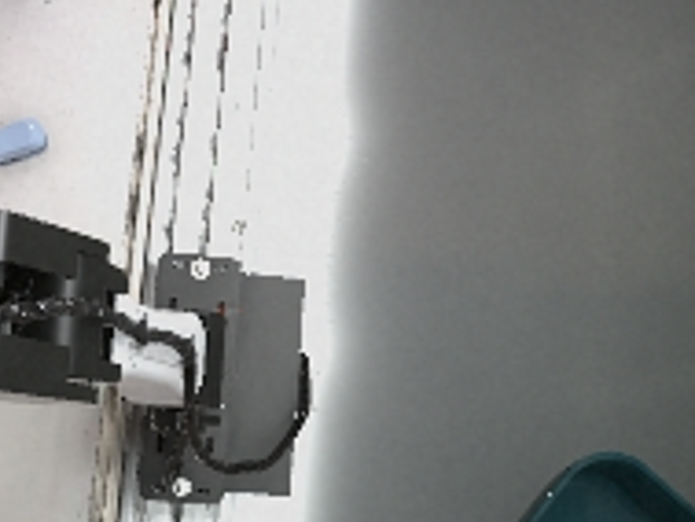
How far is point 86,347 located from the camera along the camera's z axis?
0.750 metres

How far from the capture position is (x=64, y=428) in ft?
3.682

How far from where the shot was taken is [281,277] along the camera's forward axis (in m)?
1.169

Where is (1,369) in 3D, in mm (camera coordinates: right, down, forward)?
(-170, 53, 682)

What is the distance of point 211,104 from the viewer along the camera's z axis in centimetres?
119.6

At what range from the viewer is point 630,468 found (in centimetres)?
116.7

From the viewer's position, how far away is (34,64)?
1160mm

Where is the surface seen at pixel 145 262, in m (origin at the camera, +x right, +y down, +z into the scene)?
(-0.171, 0.001, 1.174)

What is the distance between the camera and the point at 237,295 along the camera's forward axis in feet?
3.761

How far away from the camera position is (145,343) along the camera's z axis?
2.700 feet

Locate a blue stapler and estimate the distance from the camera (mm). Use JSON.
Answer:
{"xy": [27, 137], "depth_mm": 1111}
